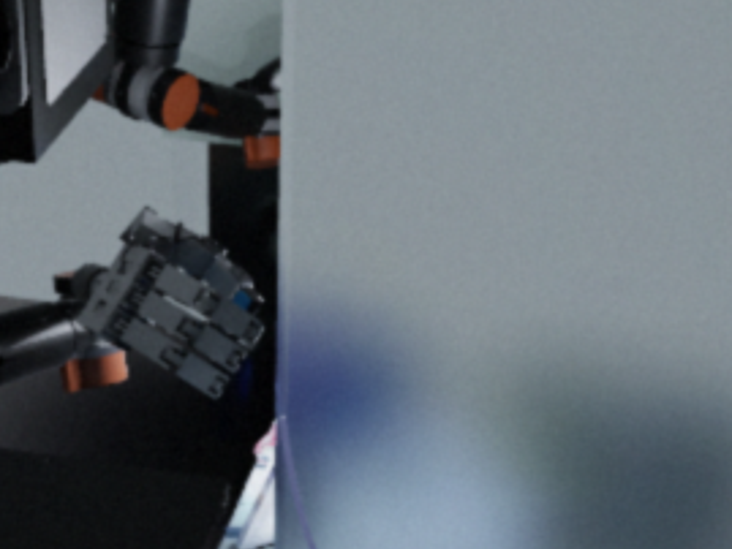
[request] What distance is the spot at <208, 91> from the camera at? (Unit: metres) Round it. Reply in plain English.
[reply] The spot at <208, 91> has a depth from the camera of 2.6 meters.
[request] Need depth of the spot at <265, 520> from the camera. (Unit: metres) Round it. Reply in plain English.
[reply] The distance from the camera to the spot at <265, 520> is 1.8 meters.
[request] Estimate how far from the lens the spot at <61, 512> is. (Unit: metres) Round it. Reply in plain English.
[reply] The camera is separated from the spot at <61, 512> by 2.6 meters.
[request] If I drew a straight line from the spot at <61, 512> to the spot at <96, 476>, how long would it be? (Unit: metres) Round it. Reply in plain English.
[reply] The real-world distance between the spot at <61, 512> and the spot at <96, 476> is approximately 0.1 meters.
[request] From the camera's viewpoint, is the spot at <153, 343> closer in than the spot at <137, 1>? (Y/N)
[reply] Y.
